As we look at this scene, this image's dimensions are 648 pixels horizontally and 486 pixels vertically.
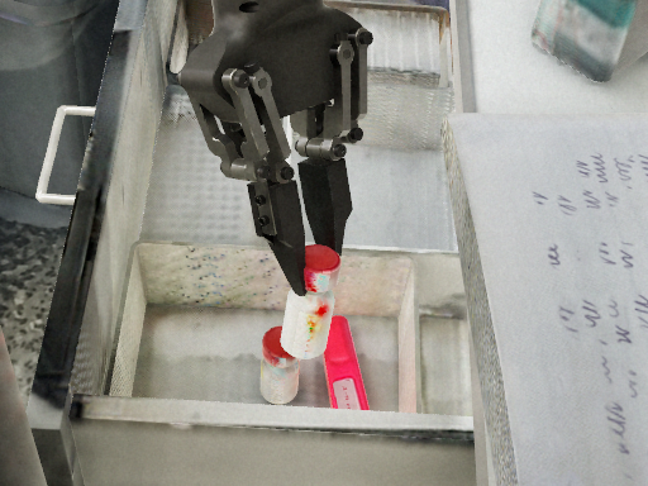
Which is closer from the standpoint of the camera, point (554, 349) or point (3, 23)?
point (554, 349)

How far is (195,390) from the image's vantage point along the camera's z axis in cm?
70.8

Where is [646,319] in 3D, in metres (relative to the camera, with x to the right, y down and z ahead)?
(0.097, 0.023, 0.343)

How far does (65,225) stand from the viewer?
1542 millimetres

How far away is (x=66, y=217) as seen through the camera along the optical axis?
155.2 cm

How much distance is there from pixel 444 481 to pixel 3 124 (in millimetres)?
1017

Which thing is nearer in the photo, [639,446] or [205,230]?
[639,446]

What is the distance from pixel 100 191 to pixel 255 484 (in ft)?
0.599

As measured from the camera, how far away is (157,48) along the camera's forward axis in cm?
80.0

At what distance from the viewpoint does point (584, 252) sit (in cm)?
35.9

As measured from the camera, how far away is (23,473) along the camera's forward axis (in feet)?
1.461

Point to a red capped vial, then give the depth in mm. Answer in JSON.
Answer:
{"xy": [309, 337], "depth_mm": 561}

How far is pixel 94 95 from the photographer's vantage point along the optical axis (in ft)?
4.580

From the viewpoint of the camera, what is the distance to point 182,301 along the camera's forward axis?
0.746 m

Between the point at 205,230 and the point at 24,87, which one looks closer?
the point at 205,230

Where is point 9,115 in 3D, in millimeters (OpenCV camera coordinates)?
(-397, -160, 1431)

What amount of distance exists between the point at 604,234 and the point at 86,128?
1137 mm

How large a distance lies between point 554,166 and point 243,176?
16.7 cm
